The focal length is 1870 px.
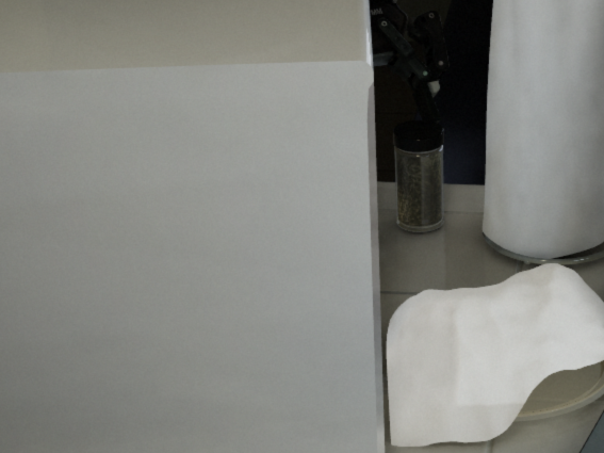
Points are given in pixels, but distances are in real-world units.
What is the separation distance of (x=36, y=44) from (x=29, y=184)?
0.091 meters

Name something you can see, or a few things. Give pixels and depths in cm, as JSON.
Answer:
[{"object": "spice jar", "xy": [414, 166], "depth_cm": 160.4}, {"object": "paper towel roll", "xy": [528, 213], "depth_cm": 155.2}, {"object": "wire paper towel stand", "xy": [527, 259], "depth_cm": 156.5}, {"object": "white cloth", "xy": [449, 338], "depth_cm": 136.0}]

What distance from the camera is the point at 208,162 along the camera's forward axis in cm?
119.1

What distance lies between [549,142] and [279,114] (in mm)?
399

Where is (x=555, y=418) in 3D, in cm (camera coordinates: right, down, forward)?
(18.3, 13.9, 135.3)

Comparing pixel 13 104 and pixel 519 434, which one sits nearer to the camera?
pixel 13 104

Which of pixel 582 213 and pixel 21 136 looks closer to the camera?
pixel 21 136

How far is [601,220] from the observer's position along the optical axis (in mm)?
1570

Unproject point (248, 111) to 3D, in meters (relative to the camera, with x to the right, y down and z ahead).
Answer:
(-0.033, -0.072, 1.175)

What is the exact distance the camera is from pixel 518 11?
1476 mm

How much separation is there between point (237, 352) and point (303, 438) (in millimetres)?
81

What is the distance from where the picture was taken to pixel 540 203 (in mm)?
1543

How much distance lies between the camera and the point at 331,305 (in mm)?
1236

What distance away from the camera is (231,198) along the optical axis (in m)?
1.202

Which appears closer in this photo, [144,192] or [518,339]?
[144,192]

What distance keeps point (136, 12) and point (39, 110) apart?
119 millimetres

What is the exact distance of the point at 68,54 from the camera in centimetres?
118.9

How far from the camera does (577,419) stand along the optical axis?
53.16 inches
